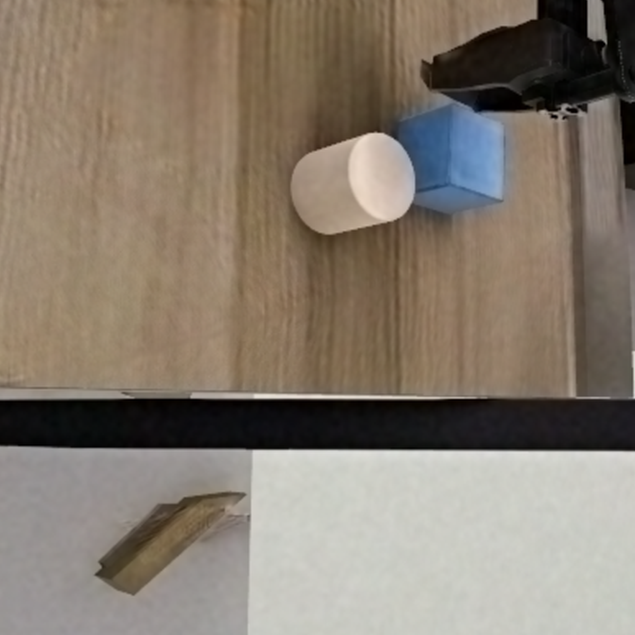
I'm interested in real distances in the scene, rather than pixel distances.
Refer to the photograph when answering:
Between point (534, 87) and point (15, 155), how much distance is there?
141 mm

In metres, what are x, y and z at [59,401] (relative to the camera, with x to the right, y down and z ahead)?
(-0.104, 0.033, 0.395)

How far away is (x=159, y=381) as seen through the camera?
27.7 cm

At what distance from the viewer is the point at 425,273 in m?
0.347

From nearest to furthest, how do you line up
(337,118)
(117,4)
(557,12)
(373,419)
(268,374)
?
(557,12), (117,4), (268,374), (337,118), (373,419)

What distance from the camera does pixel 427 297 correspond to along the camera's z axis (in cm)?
34.7

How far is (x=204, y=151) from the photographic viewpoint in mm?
291

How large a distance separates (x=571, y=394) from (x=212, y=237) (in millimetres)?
183

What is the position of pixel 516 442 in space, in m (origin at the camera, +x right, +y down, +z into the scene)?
(0.076, 0.047, 0.364)

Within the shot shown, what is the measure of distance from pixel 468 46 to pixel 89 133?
111mm

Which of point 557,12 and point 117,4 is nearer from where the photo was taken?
point 557,12

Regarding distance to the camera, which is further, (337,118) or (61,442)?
(61,442)

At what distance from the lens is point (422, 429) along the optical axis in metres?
0.369

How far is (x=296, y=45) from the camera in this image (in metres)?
0.317

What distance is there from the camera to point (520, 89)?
249 millimetres

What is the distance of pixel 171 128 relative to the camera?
0.284 m

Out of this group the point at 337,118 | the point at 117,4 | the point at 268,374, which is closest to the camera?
the point at 117,4

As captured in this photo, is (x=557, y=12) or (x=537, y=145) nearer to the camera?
(x=557, y=12)

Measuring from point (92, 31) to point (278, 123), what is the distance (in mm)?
68

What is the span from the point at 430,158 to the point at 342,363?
0.078 meters

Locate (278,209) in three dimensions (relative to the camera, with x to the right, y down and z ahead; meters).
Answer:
(-0.013, -0.036, 0.307)

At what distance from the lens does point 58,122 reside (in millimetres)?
262

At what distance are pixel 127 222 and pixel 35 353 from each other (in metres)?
0.046
